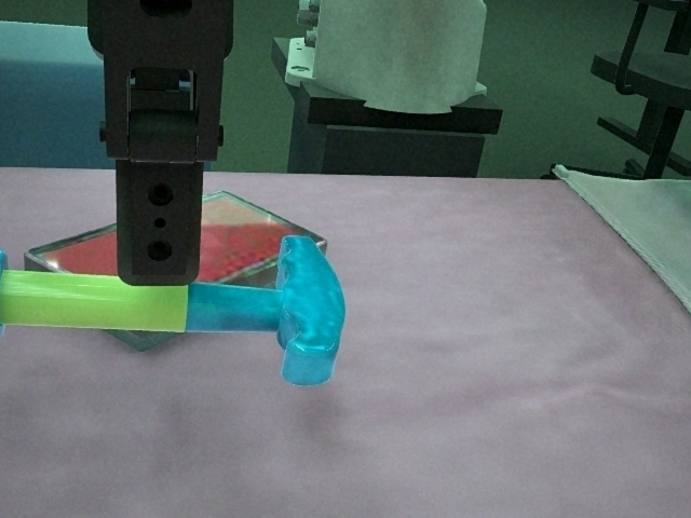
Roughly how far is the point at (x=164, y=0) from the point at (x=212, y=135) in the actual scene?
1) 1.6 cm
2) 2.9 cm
2
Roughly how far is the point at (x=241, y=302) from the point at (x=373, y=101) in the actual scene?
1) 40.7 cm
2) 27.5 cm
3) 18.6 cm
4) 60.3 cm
1
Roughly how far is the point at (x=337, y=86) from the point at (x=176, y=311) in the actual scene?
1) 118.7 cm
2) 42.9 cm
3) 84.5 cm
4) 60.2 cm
2
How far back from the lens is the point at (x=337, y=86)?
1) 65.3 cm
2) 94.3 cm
1
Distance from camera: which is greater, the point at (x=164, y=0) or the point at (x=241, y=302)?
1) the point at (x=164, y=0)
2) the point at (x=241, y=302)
2
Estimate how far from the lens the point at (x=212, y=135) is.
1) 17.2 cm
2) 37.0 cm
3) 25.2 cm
1
